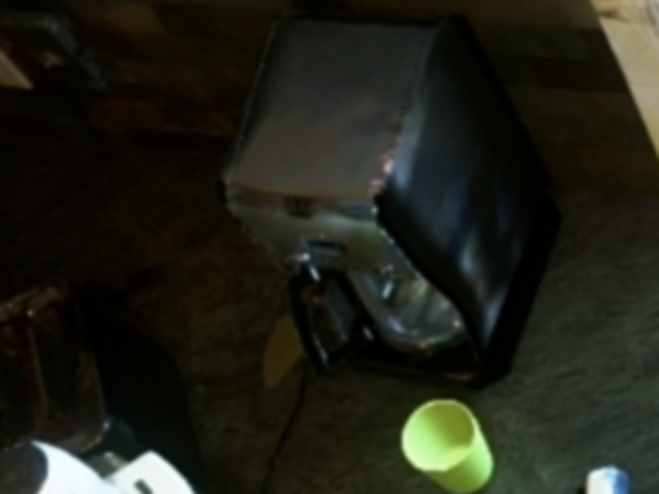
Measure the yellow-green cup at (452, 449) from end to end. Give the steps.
Real size ≈ 9.6 cm
Opposite edges: (415, 412), (484, 481)
Size in the image = √((484 − 415)² + (481 − 412)²) = 98 px
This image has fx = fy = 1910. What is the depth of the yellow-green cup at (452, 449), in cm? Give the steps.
Distance = focal length × real size ÷ size in the image = 1910 × 9.6 ÷ 98 = 187.1 cm
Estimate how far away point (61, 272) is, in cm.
218.2
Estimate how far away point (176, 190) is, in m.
2.179
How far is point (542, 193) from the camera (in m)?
1.965
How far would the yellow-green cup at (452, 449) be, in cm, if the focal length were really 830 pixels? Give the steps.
Distance = focal length × real size ÷ size in the image = 830 × 9.6 ÷ 98 = 81.3 cm
